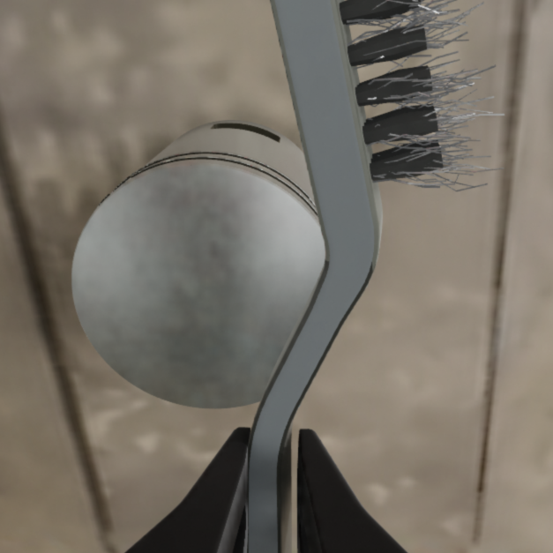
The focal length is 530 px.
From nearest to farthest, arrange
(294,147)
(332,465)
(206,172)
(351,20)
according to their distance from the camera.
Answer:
(351,20) < (332,465) < (206,172) < (294,147)

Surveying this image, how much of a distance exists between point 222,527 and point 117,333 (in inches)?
2.75

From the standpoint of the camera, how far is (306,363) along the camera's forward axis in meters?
0.089

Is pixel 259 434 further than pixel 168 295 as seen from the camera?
No

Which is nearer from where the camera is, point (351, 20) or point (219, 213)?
point (351, 20)

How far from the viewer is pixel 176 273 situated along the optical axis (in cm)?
12.0

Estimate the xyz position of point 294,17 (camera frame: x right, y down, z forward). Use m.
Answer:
(0.002, -0.033, 0.068)

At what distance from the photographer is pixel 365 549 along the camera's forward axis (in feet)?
0.219

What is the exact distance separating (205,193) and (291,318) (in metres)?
0.036

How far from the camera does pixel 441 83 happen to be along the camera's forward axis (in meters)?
0.069

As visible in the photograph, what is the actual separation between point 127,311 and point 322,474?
63 mm

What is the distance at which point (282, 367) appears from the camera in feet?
0.297

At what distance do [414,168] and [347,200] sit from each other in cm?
1.0

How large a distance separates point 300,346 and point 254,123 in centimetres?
11.4

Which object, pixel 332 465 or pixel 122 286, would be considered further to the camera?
pixel 122 286

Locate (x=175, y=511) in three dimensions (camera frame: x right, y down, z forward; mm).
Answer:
(-14, 33, 75)

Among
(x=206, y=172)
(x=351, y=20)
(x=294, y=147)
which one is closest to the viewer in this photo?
(x=351, y=20)

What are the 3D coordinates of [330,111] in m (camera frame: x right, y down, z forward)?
(0.007, -0.022, 0.071)

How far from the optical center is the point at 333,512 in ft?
0.248

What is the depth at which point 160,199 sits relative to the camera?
11.8cm

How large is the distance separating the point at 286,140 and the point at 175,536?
0.450 feet

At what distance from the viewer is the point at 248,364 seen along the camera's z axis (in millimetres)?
132

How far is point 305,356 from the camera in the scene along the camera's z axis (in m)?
0.089
